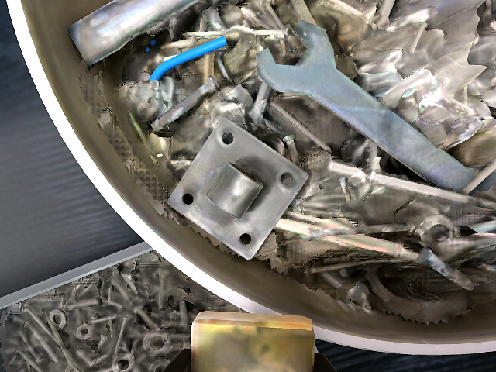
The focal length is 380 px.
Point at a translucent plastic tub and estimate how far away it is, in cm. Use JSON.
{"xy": [33, 289], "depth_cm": 17.7}
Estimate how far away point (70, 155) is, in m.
0.224
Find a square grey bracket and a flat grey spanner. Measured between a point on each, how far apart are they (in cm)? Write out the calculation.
Square grey bracket: at (243, 201), depth ≈ 11.8 cm
Flat grey spanner: at (324, 81), depth ≈ 12.3 cm
Offset in the image plane ≈ 4.6 cm
Depth offset = 12.3 - 11.8 = 0.5 cm
Distance = √(offset in the image plane² + depth offset²) = √(4.6² + 0.5²) = 4.6 cm
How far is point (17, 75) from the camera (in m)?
0.218
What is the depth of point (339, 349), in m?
0.238
